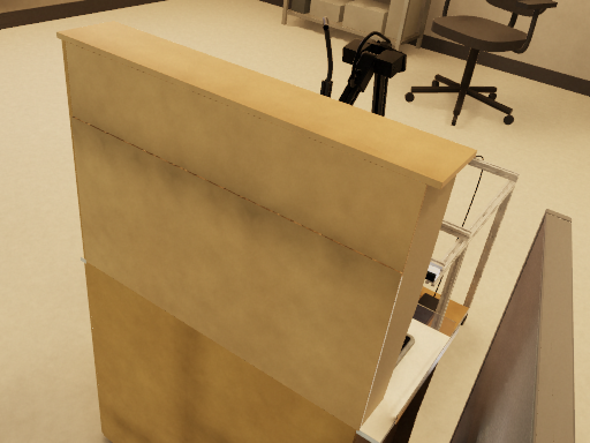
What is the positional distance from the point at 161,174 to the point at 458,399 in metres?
1.146

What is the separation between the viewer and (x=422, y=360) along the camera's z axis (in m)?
1.005

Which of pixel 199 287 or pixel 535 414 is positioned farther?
pixel 199 287

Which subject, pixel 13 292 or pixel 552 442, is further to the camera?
pixel 13 292

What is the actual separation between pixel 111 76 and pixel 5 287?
3.916 ft

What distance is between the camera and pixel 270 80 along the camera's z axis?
829 millimetres

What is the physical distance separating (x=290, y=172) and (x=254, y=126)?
0.249 ft

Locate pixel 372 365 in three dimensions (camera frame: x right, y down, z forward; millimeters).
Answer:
(106, 195, 795)

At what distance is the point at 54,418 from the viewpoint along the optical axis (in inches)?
56.50

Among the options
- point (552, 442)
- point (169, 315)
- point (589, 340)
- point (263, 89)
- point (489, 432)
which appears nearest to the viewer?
point (552, 442)

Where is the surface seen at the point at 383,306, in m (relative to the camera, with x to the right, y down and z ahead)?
(0.112, 0.108, 0.742)

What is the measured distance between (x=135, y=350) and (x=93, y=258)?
0.201 meters

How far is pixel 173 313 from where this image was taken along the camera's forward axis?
1.022m

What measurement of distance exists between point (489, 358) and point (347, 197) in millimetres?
619

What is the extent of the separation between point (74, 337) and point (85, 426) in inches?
12.30

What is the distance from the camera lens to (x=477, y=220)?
4.603 ft

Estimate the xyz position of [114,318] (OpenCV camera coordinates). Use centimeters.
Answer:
(-35.5, 19.2, 114.9)

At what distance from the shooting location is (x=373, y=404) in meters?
0.879

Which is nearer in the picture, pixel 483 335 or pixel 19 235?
pixel 483 335

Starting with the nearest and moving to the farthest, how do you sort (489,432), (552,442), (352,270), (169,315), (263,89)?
1. (552,442)
2. (352,270)
3. (263,89)
4. (489,432)
5. (169,315)

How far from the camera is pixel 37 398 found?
147.7cm

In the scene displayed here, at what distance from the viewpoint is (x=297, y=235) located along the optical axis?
0.777 m

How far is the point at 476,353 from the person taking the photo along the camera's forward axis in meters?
1.794
